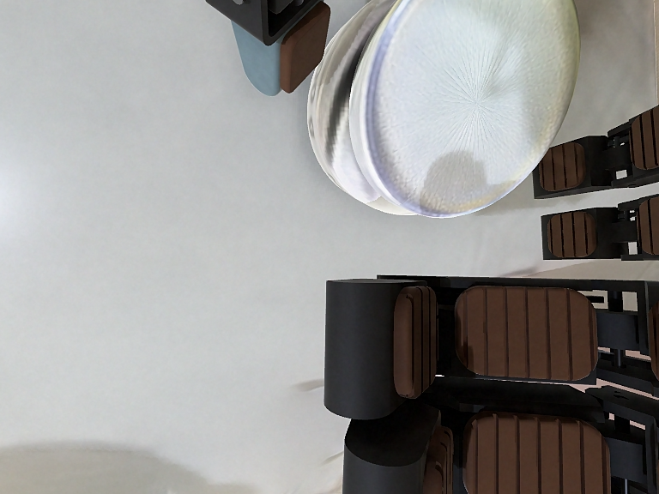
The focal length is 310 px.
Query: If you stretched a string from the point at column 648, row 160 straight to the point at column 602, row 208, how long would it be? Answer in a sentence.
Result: That's roughly 0.024 m.
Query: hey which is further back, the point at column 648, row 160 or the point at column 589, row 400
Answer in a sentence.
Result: I think the point at column 648, row 160.
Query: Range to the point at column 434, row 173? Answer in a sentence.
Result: Its depth is about 0.103 m.
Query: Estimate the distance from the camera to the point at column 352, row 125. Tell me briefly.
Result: Looks like 0.101 m.
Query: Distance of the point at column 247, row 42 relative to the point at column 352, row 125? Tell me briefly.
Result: Somewhere around 0.038 m.
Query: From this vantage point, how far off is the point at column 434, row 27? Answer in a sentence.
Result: That's 0.083 m.
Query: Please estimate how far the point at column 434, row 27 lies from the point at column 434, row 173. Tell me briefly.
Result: About 0.041 m, straight-line.
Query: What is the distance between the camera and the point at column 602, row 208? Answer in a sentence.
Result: The depth is 0.115 m.
